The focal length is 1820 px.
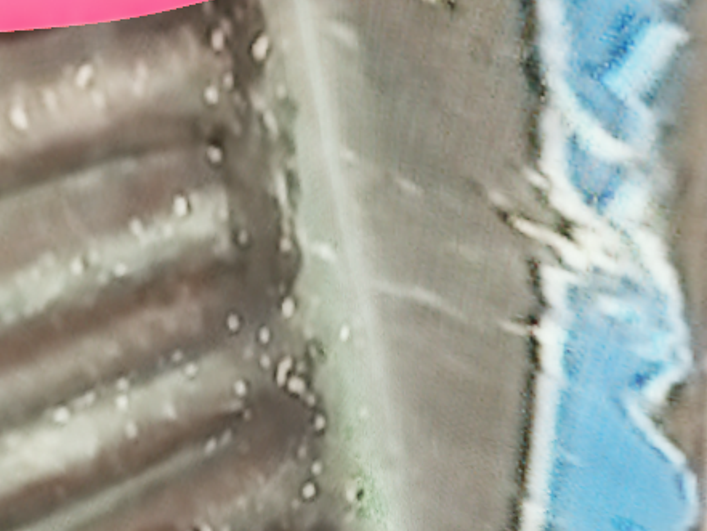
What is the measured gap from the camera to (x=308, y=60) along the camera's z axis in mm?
336

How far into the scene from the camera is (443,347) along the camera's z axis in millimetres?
345

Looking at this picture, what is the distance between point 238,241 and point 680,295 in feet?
0.267

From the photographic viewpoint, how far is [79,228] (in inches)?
12.40

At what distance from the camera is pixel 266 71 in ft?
1.091

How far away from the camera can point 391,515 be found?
361 millimetres

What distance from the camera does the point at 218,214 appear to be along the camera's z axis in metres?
0.331

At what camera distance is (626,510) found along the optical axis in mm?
334

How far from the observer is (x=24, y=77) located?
0.307m

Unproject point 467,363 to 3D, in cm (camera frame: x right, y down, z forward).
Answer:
(2.1, 1.8, 34.3)

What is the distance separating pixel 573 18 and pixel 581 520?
0.322ft

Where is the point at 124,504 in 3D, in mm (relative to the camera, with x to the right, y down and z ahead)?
(-40, 42, 326)

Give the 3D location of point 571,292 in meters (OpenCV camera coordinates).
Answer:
(0.039, 0.005, 0.322)

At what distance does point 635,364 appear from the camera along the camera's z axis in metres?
0.320

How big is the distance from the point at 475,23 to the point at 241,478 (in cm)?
9.5

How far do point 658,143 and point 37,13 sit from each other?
0.102m
